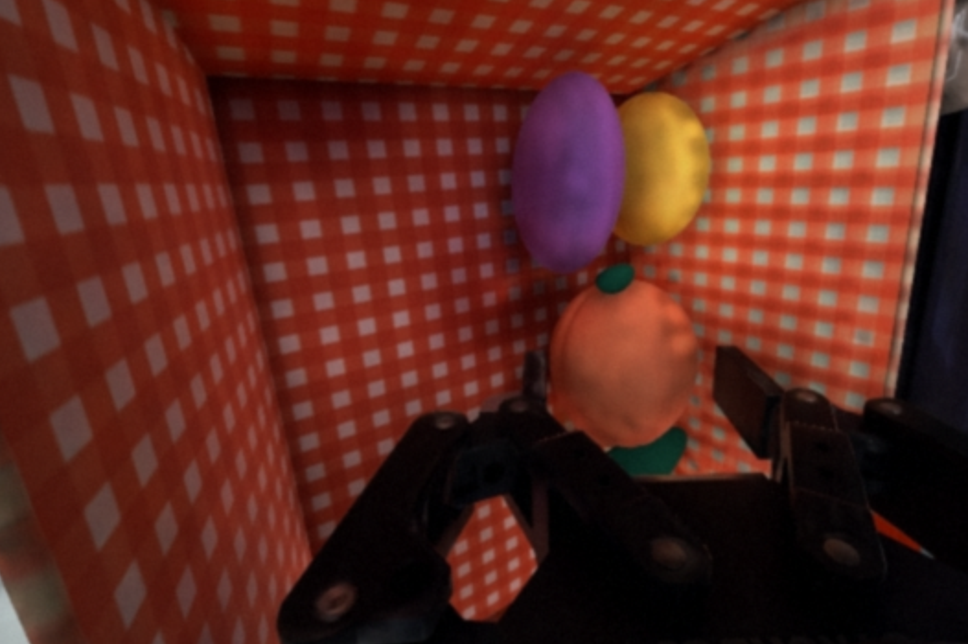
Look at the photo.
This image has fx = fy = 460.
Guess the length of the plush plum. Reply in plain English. The real-world length of the plush plum comes to approximately 2.3 in.
